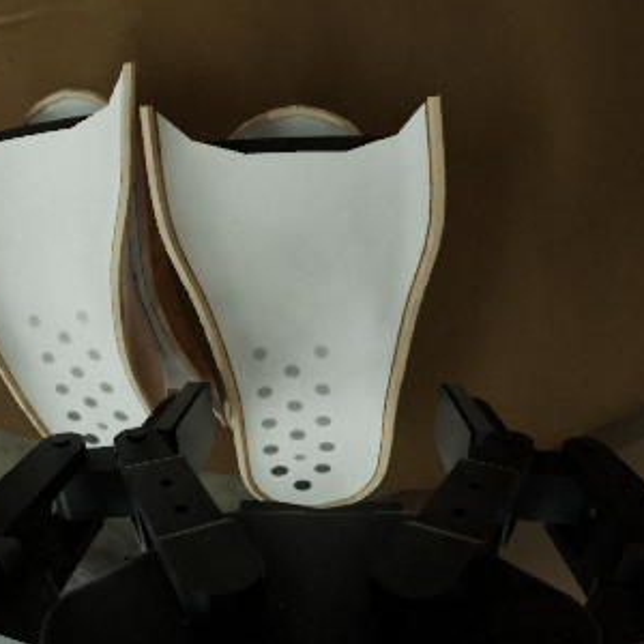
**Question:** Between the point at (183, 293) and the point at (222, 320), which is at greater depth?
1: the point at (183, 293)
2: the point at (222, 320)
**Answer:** 1: the point at (183, 293)

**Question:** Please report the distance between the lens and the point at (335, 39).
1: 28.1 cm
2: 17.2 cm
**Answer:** 2: 17.2 cm

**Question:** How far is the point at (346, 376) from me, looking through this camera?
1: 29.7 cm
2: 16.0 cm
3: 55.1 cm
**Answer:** 2: 16.0 cm

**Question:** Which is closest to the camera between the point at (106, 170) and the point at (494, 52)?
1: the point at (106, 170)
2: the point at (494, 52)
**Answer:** 1: the point at (106, 170)

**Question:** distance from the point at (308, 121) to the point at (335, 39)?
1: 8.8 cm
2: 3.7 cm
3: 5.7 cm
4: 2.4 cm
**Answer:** 3: 5.7 cm

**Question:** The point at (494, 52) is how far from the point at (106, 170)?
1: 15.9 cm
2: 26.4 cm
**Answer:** 1: 15.9 cm

